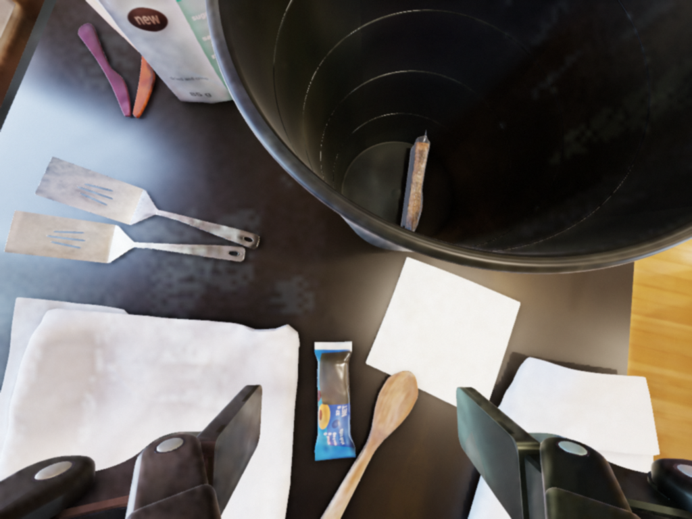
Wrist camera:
Query: Estimate the true distance between the brown snack bar seen at (414, 180) and the white napkin seen at (458, 346).
A) 15 cm
B) 6 cm
C) 23 cm
D) 9 cm
Result: C
Query: Estimate the true distance between the small blue packet seen at (335, 416) and the orange plastic knife seen at (144, 88).
A) 55 cm
B) 110 cm
Result: A
Query: Estimate the true distance between the wooden spoon seen at (390, 409) and the surface at (665, 192).
A) 33 cm
B) 47 cm
C) 67 cm
Result: A
Query: Estimate the true distance between the purple plastic knife seen at (94, 42) and the slotted metal spatula seen at (61, 178).
A) 36 cm
B) 24 cm
C) 16 cm
D) 11 cm
Result: B
Query: Estimate the true distance between the surface at (106, 193) and the surface at (627, 247).
A) 52 cm
B) 108 cm
Result: A
Query: Estimate the true distance between the surface at (210, 45) and the surface at (9, 282).
A) 63 cm
B) 42 cm
Result: B
